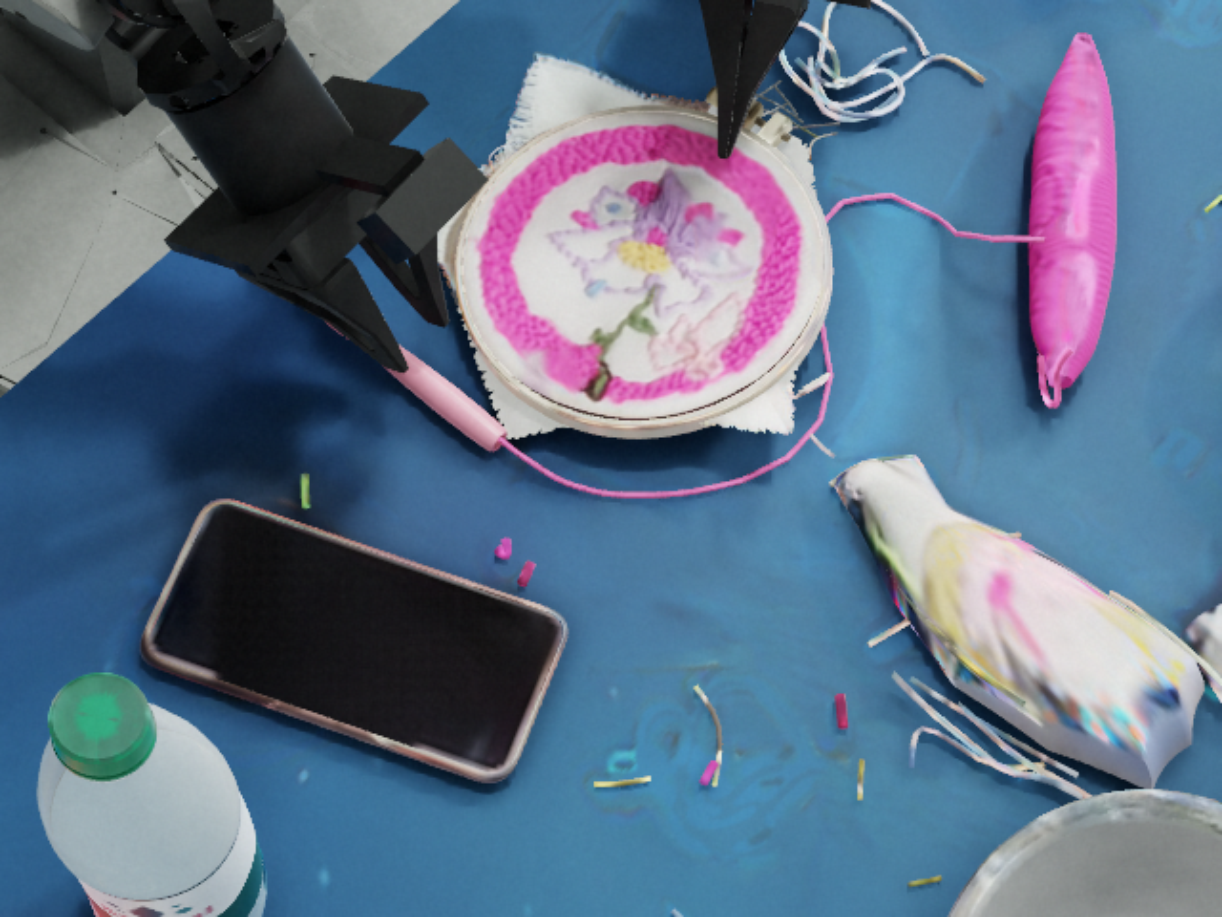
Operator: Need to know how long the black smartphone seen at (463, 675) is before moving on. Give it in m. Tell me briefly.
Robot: Maybe 0.16 m.
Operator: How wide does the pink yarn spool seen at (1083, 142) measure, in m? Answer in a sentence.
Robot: I'd estimate 0.04 m.
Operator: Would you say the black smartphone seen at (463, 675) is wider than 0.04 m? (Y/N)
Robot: Y
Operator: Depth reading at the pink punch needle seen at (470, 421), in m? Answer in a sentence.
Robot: I'd say 1.23 m.
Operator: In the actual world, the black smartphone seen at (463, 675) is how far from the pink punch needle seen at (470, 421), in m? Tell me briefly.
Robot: Estimated: 0.11 m.
